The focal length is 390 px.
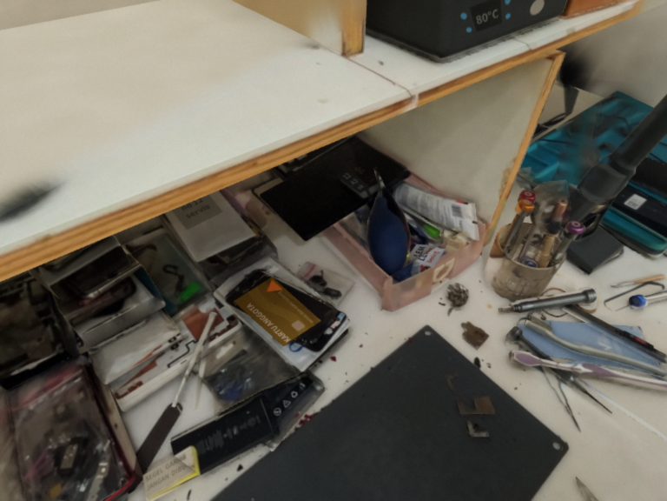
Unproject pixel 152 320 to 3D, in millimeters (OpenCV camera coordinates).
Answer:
(-219, 85, 472)

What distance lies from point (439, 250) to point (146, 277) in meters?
0.365

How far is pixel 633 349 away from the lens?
477 mm

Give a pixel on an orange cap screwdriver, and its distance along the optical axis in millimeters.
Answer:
[520, 208], 464 millimeters

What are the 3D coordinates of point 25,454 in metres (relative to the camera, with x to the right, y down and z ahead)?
(-0.283, 0.187, 0.359)

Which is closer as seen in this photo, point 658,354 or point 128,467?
point 128,467

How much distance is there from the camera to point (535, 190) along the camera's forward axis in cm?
49.3

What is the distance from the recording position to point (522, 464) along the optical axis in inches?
15.36

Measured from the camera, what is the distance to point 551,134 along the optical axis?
2.512ft

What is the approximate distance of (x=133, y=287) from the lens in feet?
1.464

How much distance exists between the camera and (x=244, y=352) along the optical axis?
448 mm

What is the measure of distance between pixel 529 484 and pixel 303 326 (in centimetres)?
27.2

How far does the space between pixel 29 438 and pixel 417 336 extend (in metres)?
0.416

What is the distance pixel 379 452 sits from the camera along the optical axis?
1.307 ft

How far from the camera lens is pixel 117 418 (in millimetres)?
410

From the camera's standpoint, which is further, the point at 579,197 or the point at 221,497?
the point at 579,197

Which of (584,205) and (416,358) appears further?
(584,205)

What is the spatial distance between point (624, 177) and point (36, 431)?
2.294ft
